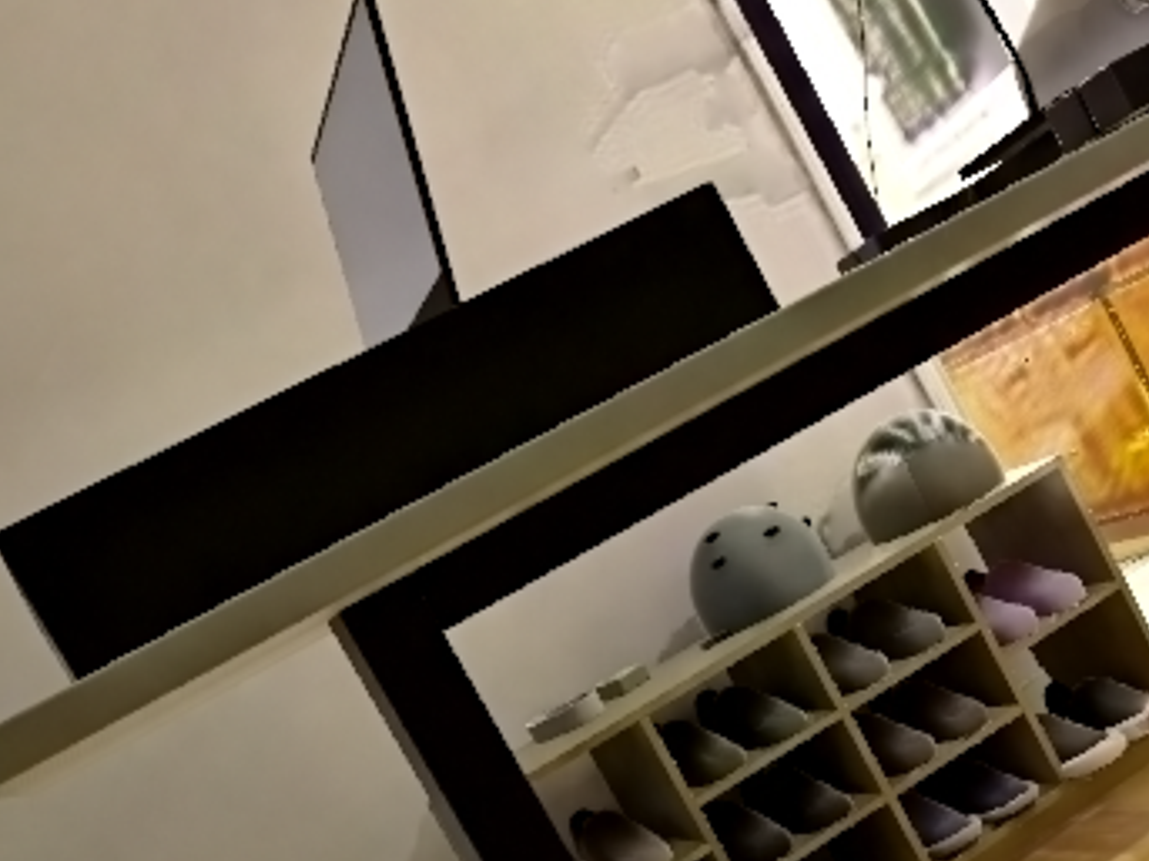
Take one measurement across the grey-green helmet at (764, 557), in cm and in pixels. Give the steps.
True span ≈ 20.4 cm
Opposite edges: (690, 595), (815, 532)
Apparent span = √((815 − 690)² + (595 − 532)²) = 140 px
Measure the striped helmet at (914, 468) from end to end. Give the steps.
True span ≈ 22.0 cm
Opposite edges: (851, 500), (981, 435)
Apparent span = √((981 − 851)² + (500 − 435)²) = 145 px
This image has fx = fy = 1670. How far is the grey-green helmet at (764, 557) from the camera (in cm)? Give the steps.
Distance from the camera = focal length × true span ÷ apparent span = 1670 × 20.4 ÷ 140 = 243.3 cm
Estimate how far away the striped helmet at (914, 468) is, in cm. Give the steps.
Distance from the camera = focal length × true span ÷ apparent span = 1670 × 22.0 ÷ 145 = 253.4 cm
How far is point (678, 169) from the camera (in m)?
2.63
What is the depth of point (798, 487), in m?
2.66
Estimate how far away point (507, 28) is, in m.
2.56
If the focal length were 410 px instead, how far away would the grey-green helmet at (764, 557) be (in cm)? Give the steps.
Distance from the camera = focal length × true span ÷ apparent span = 410 × 20.4 ÷ 140 = 59.7 cm
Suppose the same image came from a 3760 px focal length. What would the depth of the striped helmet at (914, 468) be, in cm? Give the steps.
Distance from the camera = focal length × true span ÷ apparent span = 3760 × 22.0 ÷ 145 = 570.5 cm
